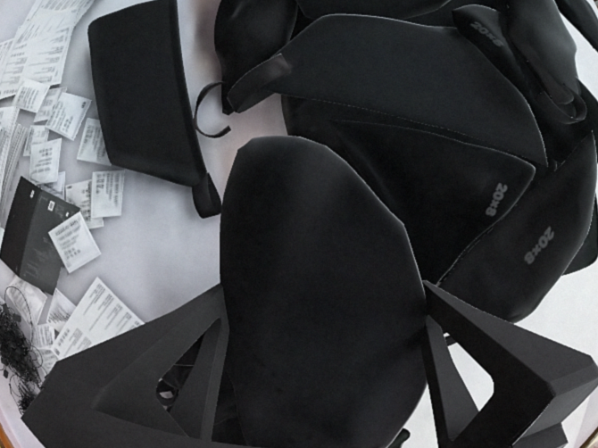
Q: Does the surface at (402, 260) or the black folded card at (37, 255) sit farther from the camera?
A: the black folded card at (37, 255)
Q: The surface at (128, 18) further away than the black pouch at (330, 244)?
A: yes
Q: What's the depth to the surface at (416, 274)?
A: 9.2 cm
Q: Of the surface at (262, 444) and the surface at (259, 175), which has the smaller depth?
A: the surface at (259, 175)
